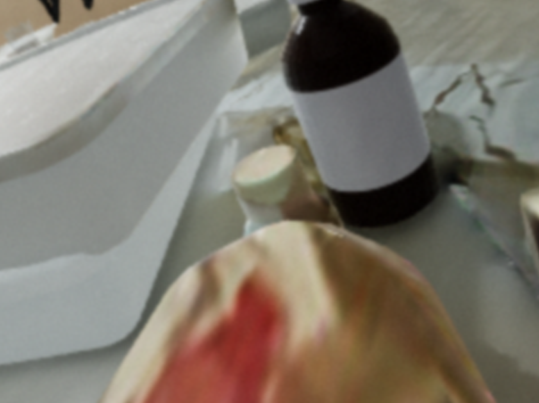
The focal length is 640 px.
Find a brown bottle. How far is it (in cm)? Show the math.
Pixel: (349, 119)
Edge pixels: (302, 130), (413, 88)
Apparent size = √((413 - 302)² + (130 - 88)²) = 119 px
Actual size ≈ 6.3 cm
Distance = focal length × actual size / apparent size = 640 × 6.3 / 119 = 33.9 cm
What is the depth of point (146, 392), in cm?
18.0
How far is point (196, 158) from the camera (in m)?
0.514
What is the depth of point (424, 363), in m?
0.145
